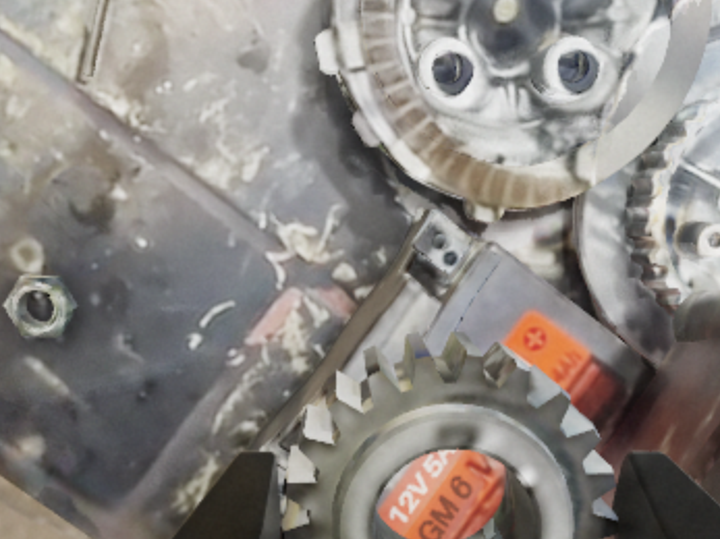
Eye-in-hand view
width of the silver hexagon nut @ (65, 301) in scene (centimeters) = 2.4
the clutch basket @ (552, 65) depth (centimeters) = 27.7
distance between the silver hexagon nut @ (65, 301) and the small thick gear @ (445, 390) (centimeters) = 24.1
